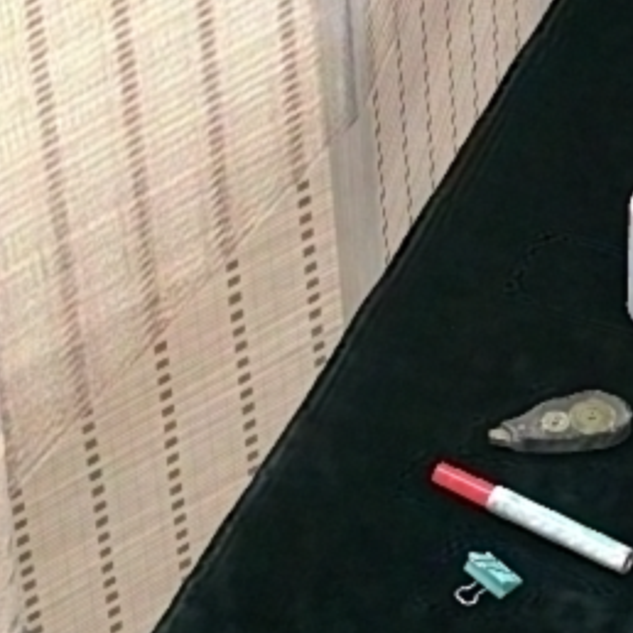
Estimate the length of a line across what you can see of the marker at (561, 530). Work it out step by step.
Real span ≈ 10.3 cm
Opposite edges: (489, 495), (632, 564)
Span in the image = √((632 - 489)² + (564 - 495)²) = 159 px
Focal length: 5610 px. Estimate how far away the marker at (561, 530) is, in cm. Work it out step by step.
Depth = focal length × real span / span in the image = 5610 × 10.3 / 159 = 363.4 cm
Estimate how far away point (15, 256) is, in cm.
398.6
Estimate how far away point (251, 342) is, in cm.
421.9
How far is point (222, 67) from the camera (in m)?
4.001
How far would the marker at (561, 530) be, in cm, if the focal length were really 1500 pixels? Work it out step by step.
Depth = focal length × real span / span in the image = 1500 × 10.3 / 159 = 97.2 cm
